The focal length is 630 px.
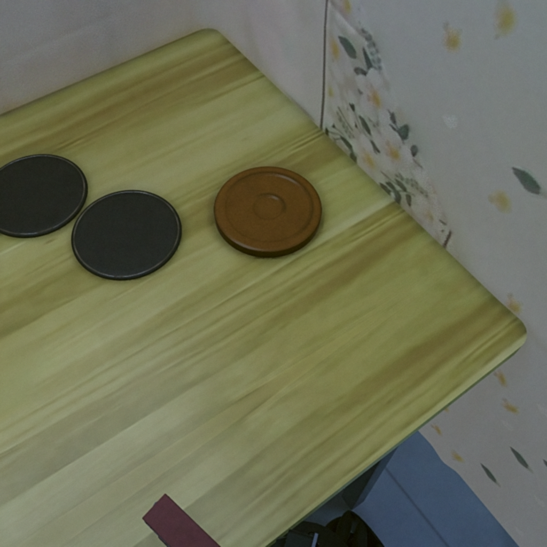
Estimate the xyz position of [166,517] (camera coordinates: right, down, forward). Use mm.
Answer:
(-64, 146, 376)

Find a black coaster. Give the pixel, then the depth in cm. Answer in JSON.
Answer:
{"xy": [59, 189], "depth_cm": 66.5}

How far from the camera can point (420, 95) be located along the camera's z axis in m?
0.538

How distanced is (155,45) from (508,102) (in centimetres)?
48.1

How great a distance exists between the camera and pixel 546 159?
1.551 ft

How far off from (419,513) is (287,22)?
0.945m

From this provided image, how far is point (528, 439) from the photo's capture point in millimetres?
706

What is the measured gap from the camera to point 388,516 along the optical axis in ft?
3.955

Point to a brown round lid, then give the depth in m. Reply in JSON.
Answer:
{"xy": [264, 221], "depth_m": 0.639}

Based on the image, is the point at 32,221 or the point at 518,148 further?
the point at 32,221

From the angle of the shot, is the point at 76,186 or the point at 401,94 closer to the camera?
the point at 401,94

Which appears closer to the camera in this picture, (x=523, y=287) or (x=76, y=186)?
(x=523, y=287)

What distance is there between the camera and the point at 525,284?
0.568 m

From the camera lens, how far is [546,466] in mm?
701

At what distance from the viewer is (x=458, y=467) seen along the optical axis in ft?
2.961

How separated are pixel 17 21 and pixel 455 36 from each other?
457mm

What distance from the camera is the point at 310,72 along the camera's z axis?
26.47 inches

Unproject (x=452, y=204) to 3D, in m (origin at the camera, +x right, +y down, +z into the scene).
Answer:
(0.169, -0.065, 0.595)

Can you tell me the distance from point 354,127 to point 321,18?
113 millimetres
